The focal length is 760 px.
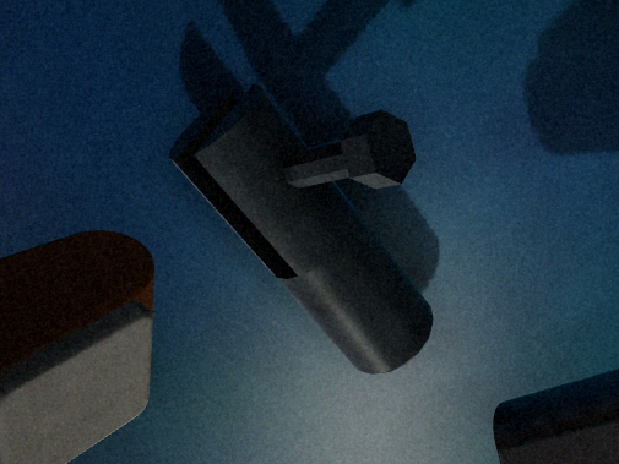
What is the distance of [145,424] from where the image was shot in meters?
0.223

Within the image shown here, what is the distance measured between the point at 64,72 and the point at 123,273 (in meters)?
0.065

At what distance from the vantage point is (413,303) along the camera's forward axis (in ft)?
0.539

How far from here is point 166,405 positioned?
217 millimetres

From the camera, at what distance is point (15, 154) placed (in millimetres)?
171

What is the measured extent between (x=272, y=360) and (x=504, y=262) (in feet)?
0.220

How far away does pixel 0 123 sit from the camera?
16.6 cm

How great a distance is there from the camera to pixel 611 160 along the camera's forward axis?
0.492 ft

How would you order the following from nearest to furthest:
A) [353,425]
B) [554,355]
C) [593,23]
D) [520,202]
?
[593,23] → [520,202] → [554,355] → [353,425]

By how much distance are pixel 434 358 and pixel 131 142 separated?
90mm

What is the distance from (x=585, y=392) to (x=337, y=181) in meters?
0.066

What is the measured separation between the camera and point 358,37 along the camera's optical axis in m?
0.142

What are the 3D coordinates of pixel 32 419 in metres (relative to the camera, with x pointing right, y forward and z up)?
(-0.035, 0.099, -0.024)

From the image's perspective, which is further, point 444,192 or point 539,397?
point 444,192

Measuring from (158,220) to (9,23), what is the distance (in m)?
0.052

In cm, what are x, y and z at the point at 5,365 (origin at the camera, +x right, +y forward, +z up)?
(-3.7, 9.4, -1.6)

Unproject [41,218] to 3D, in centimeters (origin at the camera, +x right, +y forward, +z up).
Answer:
(-6.3, 18.1, 0.3)

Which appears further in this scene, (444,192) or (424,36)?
(444,192)

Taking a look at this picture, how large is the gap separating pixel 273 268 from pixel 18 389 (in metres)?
0.070

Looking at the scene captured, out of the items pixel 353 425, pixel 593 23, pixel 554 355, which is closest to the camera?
pixel 593 23

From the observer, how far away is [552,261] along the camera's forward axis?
0.548 feet

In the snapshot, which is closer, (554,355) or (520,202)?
(520,202)

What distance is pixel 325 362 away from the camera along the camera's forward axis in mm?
197
